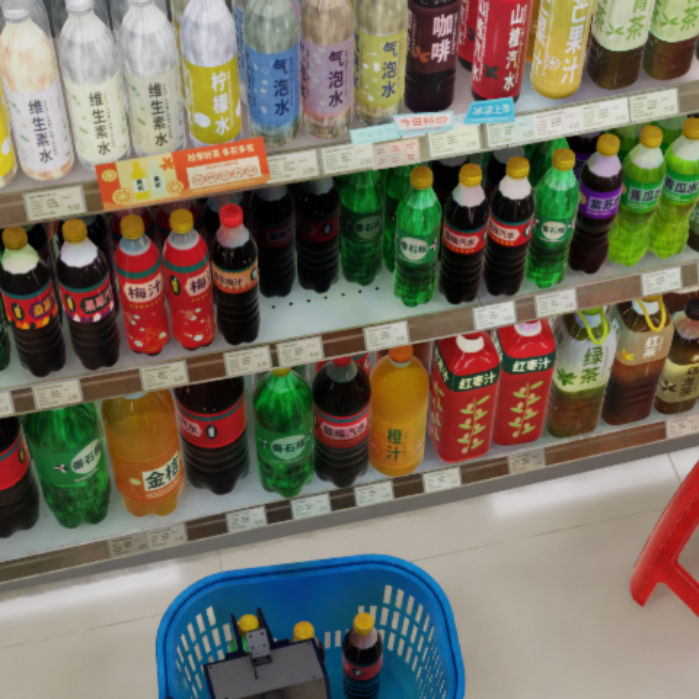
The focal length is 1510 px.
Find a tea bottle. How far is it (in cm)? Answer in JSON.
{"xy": [612, 72], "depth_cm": 184.9}
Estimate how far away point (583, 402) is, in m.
2.40
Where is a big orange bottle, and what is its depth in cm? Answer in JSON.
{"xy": [153, 478], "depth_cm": 225.9}
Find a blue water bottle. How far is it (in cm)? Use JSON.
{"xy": [270, 102], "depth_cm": 173.5}
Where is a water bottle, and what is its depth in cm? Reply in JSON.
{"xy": [91, 57], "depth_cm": 162.6}
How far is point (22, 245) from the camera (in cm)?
184.1
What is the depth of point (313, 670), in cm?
197.4
